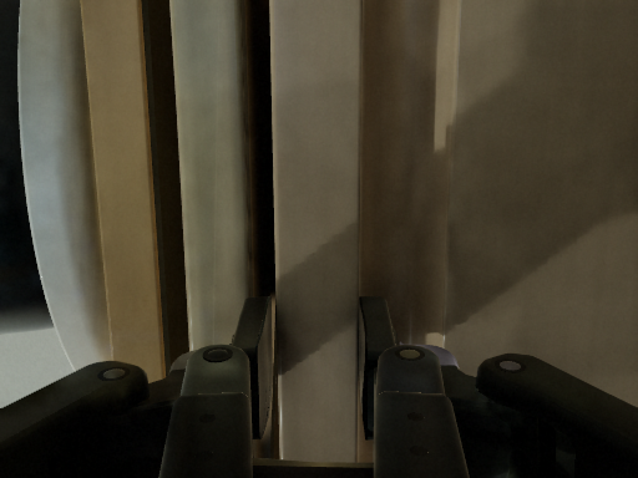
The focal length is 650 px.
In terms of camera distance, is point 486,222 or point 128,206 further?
point 128,206

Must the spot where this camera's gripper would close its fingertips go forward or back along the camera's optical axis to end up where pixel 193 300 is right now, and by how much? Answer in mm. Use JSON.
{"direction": "forward", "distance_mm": 40}

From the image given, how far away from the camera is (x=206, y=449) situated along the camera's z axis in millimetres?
88

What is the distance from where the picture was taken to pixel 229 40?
19.3cm

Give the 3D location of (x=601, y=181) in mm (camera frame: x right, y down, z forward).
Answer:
(69, -14, 160)

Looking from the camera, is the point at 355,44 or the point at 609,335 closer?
the point at 355,44

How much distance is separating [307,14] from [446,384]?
8.6 centimetres

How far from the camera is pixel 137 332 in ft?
0.76

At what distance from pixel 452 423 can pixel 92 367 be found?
0.07 meters

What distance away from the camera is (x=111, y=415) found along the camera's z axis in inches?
4.46

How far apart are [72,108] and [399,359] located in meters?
0.15

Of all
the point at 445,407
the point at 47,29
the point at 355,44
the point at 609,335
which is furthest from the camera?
the point at 47,29

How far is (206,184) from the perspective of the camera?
0.669 ft

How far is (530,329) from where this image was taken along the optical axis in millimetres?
168

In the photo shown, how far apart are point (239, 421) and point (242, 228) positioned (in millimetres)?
117

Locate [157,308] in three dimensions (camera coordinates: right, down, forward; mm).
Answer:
(-56, 24, 229)

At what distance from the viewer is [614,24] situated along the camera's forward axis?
15.0 centimetres

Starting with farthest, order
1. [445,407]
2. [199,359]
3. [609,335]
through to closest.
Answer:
[609,335]
[199,359]
[445,407]

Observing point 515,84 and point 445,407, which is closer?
point 445,407

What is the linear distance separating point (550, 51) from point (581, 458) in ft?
0.30

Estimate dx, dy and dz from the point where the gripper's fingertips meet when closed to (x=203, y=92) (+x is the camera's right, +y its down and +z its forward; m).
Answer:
(-0.034, -0.069, 0.024)

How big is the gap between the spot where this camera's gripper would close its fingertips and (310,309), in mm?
12

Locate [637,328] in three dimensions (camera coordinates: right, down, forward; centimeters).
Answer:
(8.3, 2.3, 17.0)

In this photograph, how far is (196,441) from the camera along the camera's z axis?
0.296ft

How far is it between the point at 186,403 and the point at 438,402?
0.04m

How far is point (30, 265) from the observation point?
268 millimetres

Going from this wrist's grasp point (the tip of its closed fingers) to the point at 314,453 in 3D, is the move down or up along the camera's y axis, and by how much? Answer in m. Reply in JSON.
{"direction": "down", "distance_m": 0.033}
